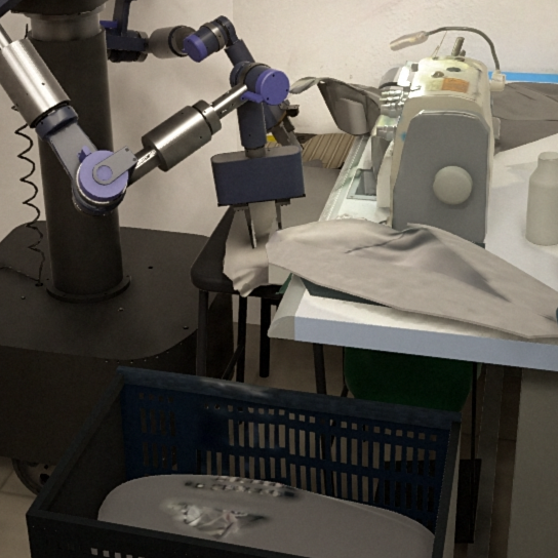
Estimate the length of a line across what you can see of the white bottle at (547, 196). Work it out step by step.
Real size ≈ 15.1 cm
Edges: (544, 246), (551, 151)
Size in the image = sqrt((551 - 544)^2 + (246 - 151)^2) = 95 px
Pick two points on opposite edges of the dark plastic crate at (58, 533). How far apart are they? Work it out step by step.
Real size ≈ 57.7 cm
Edges: (54, 469), (458, 469)
Size in the image = 458 - 54 = 404 px
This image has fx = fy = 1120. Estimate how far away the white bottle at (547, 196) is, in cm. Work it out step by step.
Depth = focal length * real size / size in the image = 1120 * 15.1 / 95 = 178.0 cm
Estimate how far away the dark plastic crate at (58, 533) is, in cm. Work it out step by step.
Depth = focal length * real size / size in the image = 1120 * 57.7 / 404 = 160.0 cm
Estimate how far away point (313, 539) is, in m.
1.655
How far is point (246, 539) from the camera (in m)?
1.667
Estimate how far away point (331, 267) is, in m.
1.699
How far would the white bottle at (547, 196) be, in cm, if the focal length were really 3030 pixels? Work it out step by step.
Depth = focal length * real size / size in the image = 3030 * 15.1 / 95 = 481.6 cm
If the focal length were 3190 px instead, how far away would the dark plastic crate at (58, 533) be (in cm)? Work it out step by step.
Depth = focal length * real size / size in the image = 3190 * 57.7 / 404 = 455.6 cm
